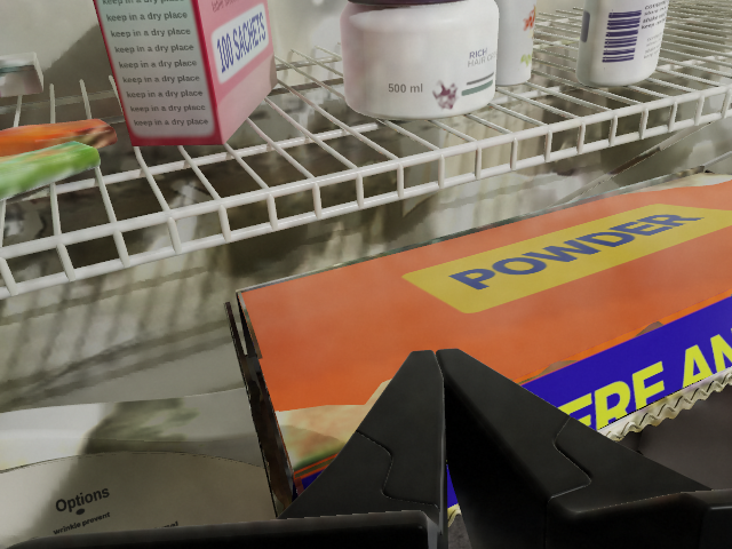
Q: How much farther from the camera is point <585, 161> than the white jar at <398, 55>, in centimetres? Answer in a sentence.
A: Compared with the white jar at <398, 55>, point <585, 161> is farther from the lens by 50.2 centimetres.
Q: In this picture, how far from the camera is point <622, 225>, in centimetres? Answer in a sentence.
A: The z-distance from the camera to point <622, 225> is 27.1 centimetres.
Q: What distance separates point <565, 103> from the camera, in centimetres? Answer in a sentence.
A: The range from the camera to point <565, 103> is 80.6 centimetres.
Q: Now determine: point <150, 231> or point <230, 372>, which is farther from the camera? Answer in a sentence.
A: In this photo, of point <150, 231> and point <230, 372>, the more distant one is point <230, 372>.
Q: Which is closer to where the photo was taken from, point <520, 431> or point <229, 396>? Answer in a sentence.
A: Comparing point <520, 431> and point <229, 396>, the smaller distance from the camera belongs to point <520, 431>.
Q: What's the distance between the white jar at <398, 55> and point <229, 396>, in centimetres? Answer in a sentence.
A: The actual distance between the white jar at <398, 55> and point <229, 396> is close to 26.6 centimetres.
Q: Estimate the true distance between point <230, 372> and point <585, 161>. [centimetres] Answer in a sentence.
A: The real-world distance between point <230, 372> and point <585, 161> is approximately 57.5 centimetres.
